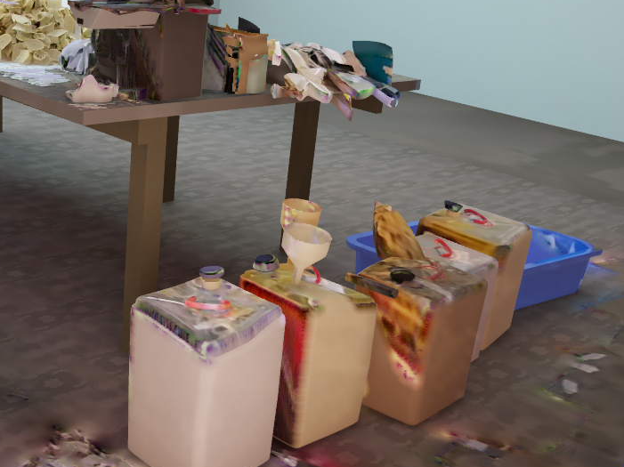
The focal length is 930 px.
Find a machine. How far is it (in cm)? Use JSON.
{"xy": [166, 24], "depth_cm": 213.8}
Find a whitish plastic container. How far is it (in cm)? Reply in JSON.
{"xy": [187, 327], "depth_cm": 181.4}
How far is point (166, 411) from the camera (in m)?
1.880
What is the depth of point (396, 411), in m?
2.262
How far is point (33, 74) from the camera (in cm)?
230.7
